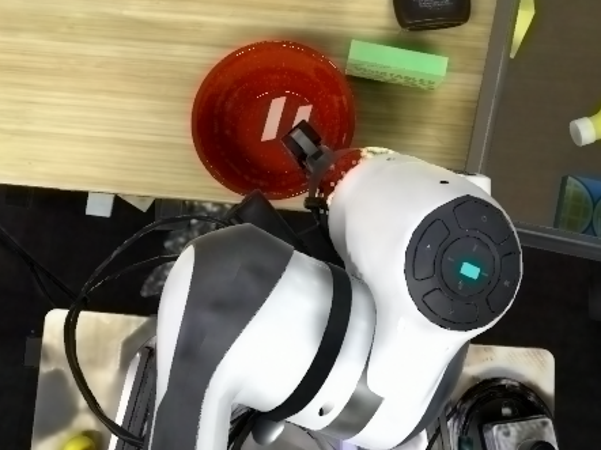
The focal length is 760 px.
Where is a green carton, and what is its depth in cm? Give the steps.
Location: (382, 70)
Opposite edges: (348, 56), (444, 74)
Size in pixels = sqrt((444 - 348)**2 + (74 - 56)**2) = 98 px
Physical size ~ 9.5 cm
Depth = focal length * physical size / size in pixels = 760 * 9.5 / 98 = 73.7 cm
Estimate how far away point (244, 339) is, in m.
0.409
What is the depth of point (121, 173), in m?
0.800
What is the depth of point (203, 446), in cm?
38.5
